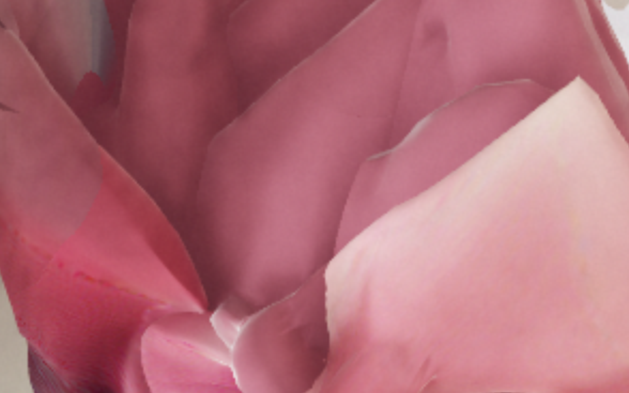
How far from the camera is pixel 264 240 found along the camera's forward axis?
0.449ft

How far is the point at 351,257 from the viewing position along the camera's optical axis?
0.12m

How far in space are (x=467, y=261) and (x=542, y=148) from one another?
15 millimetres

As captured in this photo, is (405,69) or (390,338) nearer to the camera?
(390,338)

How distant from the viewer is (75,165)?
0.417 feet

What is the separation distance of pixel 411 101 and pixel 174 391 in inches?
2.38

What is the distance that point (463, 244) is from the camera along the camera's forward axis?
0.340 feet

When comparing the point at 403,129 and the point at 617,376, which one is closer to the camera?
the point at 617,376

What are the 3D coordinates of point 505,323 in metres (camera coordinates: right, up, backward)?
(0.022, -0.014, -0.105)

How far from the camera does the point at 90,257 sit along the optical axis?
5.20 inches

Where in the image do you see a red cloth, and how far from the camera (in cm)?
(180, 118), 14.8 cm

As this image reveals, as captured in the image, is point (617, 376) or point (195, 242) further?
point (195, 242)

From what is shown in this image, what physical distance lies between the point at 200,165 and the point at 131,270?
0.02 meters

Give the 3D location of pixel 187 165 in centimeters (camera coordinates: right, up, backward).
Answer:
(-2.0, 0.5, -14.8)

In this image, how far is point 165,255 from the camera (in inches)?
5.26

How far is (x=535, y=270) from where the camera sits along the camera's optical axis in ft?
0.34

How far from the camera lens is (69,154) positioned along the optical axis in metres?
0.13
